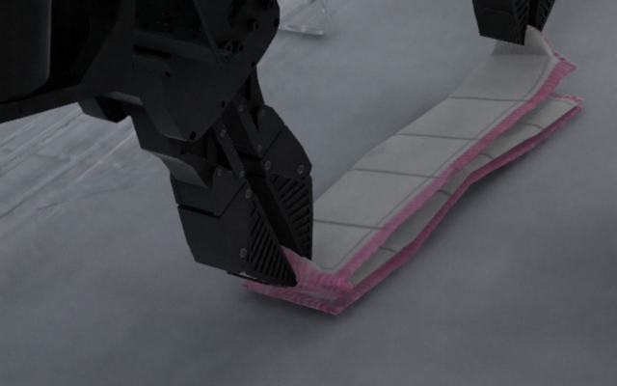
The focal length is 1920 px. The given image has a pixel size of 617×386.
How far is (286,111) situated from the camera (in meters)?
1.114

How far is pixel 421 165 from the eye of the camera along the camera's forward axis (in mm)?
980

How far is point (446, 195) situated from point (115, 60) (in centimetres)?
30.8

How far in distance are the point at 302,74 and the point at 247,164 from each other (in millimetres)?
287

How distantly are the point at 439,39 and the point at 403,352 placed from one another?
1.120 ft

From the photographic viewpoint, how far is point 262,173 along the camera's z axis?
34.41 inches

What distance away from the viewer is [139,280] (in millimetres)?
968

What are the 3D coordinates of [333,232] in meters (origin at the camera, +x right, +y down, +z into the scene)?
(0.012, 0.019, 0.941)

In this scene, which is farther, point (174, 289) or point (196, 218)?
point (174, 289)

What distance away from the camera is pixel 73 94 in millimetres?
678

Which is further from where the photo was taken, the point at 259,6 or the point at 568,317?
the point at 568,317

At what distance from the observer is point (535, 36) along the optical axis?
1.057 metres

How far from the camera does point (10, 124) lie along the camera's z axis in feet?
3.779

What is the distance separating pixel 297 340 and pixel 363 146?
0.630ft

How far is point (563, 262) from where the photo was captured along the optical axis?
3.033 ft

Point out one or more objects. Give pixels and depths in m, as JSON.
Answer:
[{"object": "white dish cloth", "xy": [465, 141], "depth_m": 0.996}]

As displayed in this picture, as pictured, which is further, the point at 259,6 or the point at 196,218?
the point at 196,218

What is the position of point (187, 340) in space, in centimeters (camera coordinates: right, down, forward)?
(-5.7, 7.0, 91.2)
